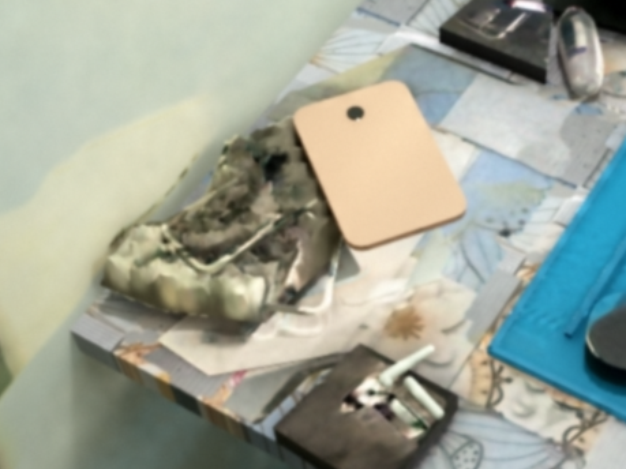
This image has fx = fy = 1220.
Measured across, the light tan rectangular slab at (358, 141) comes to 97 mm.
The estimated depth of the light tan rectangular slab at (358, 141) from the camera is 935 mm.
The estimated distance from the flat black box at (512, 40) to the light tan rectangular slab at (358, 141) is 201 mm.
